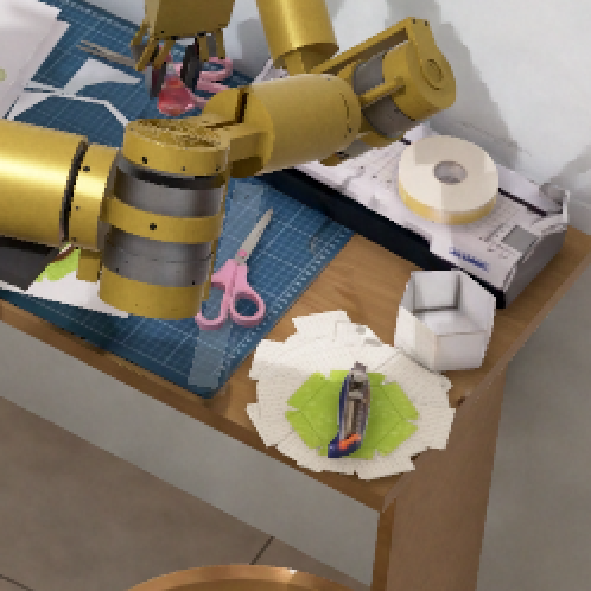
From the image, the width of the tape roll seen at (459, 155) is estimated at 0.1 meters.
In camera coordinates, the tape roll seen at (459, 155) has a depth of 4.1 meters.
The distance separating the pink scissors seen at (240, 288) and the tape roll seen at (459, 155) is roughly 0.3 meters.
